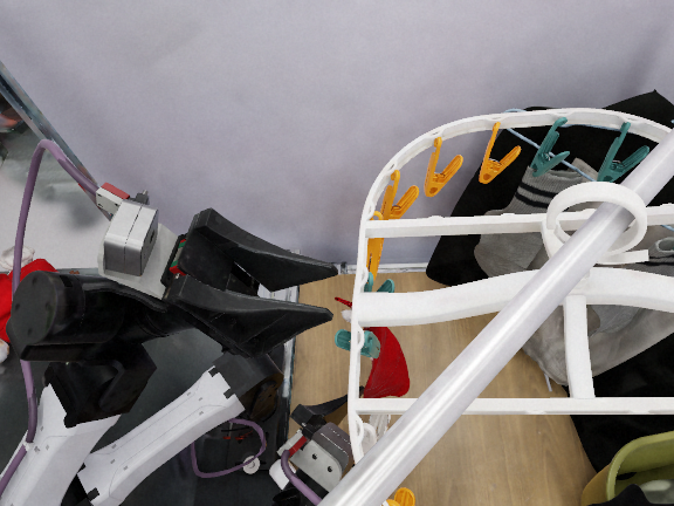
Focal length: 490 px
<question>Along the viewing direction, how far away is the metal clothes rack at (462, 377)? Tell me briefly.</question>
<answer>The metal clothes rack at (462, 377) lies at roughly 0.231 m from the camera.</answer>
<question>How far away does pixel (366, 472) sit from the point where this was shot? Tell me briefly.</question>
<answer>Pixel (366, 472) lies at roughly 0.215 m from the camera.</answer>
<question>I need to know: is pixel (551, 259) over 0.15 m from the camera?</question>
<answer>yep</answer>
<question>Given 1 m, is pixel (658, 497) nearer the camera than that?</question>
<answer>yep</answer>
